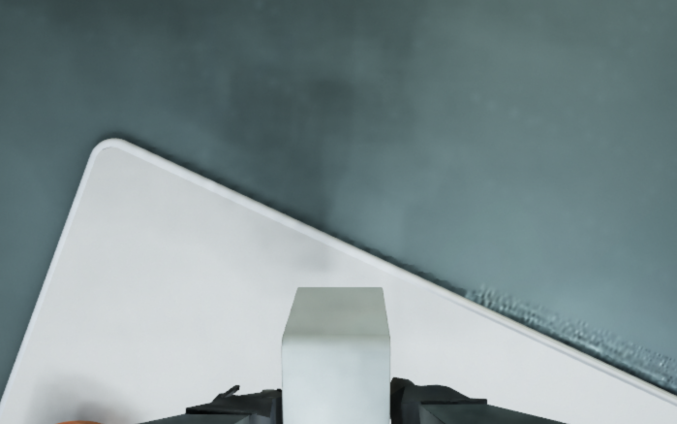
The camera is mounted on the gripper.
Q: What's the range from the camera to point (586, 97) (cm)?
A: 18.9
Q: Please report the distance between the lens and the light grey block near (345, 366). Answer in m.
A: 0.119
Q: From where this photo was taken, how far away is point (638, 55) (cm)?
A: 18.6
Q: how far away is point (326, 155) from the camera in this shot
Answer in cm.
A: 19.9
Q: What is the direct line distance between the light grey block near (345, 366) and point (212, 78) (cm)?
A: 11.5
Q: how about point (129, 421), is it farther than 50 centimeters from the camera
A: no
